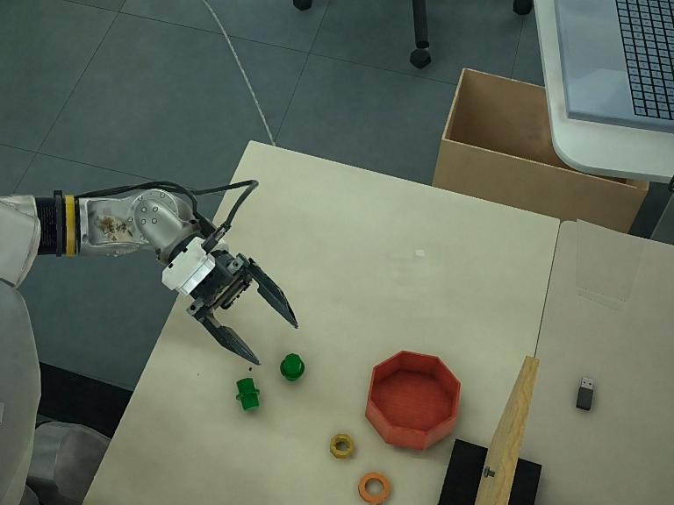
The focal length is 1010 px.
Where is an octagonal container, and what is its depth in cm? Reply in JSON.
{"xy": [411, 390], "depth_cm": 107.5}
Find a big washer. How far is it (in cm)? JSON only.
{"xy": [363, 494], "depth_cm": 100.0}
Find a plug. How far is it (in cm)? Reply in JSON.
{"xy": [248, 396], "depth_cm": 104.1}
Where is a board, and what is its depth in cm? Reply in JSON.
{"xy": [472, 479], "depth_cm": 100.2}
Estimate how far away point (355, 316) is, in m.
1.132
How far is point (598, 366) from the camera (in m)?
1.111
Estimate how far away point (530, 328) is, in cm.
113.6
